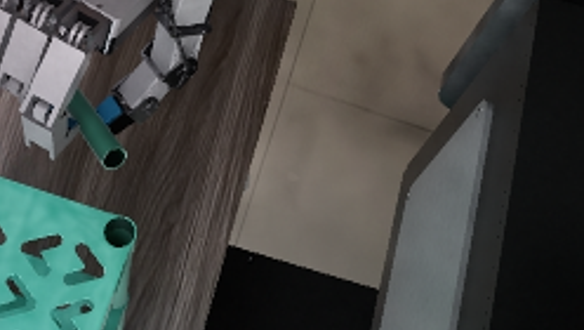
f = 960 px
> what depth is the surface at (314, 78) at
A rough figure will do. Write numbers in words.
two hundred centimetres
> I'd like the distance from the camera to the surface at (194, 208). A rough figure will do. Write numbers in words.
one hundred eight centimetres
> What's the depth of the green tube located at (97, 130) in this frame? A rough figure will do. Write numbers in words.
seventy-five centimetres
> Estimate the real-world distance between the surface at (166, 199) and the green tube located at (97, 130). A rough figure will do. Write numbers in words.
thirty-three centimetres
